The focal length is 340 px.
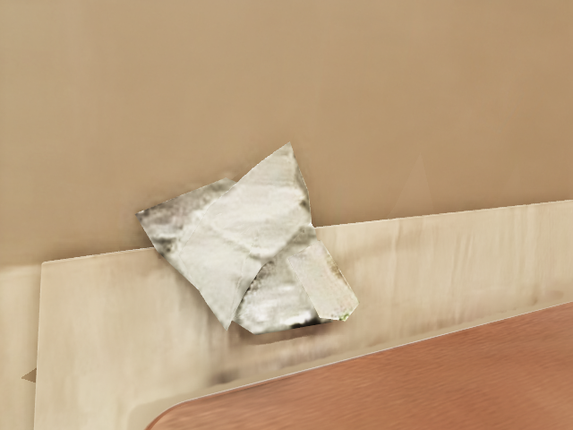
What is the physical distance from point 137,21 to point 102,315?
0.256 feet

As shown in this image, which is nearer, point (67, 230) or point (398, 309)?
point (67, 230)

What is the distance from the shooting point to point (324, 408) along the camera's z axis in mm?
78

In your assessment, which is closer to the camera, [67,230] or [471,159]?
[67,230]

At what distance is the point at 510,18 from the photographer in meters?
0.127

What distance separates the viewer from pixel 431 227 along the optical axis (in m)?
0.125

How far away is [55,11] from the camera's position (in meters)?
0.082

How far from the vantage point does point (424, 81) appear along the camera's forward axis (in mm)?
120

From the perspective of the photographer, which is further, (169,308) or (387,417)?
(169,308)

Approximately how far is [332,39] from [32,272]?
10.7 cm

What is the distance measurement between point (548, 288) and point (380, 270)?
8.5cm

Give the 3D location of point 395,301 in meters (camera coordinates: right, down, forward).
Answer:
(0.040, 0.031, 0.124)

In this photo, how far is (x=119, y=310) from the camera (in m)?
0.093

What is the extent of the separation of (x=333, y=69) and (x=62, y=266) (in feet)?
0.312

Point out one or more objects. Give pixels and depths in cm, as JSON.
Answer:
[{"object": "crumpled silver tape", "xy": [250, 218], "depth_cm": 10.0}]

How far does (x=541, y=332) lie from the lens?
4.19 inches

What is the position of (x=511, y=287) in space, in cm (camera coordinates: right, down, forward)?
(9.3, 3.0, 14.1)

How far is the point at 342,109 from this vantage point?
0.112 metres
